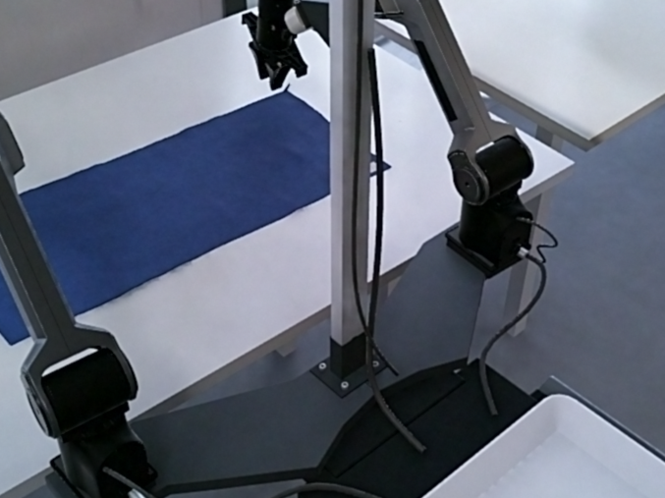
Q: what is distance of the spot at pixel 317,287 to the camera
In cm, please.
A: 131 centimeters
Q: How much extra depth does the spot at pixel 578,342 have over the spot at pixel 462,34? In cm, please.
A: 44 centimeters
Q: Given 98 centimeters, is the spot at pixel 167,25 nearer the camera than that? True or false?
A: false
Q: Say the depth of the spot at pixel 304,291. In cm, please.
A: 130 centimeters
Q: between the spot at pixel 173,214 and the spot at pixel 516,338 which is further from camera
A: the spot at pixel 516,338
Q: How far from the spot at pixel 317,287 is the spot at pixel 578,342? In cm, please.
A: 113 centimeters
